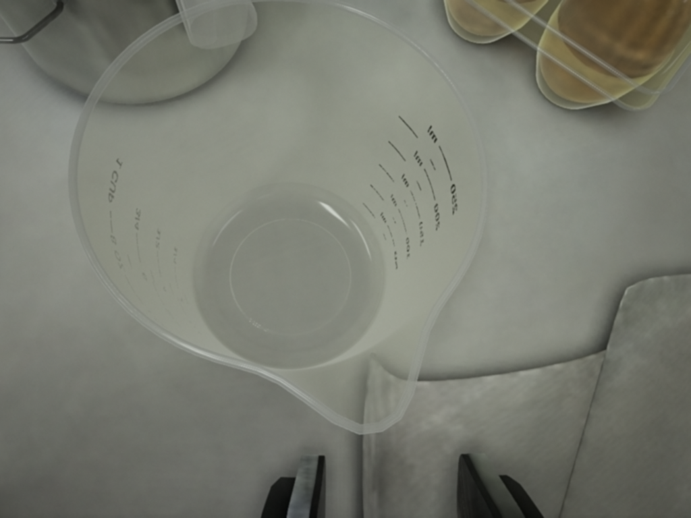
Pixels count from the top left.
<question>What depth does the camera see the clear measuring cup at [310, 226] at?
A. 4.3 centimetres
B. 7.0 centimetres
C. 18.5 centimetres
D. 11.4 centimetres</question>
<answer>C.</answer>
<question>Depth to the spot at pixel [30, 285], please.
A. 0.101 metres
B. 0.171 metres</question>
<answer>B.</answer>
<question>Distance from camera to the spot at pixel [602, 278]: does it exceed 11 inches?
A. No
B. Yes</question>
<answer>A.</answer>
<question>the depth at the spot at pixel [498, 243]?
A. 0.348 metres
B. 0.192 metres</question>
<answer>B.</answer>
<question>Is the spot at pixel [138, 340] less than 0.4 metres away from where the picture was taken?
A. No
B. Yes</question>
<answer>B.</answer>
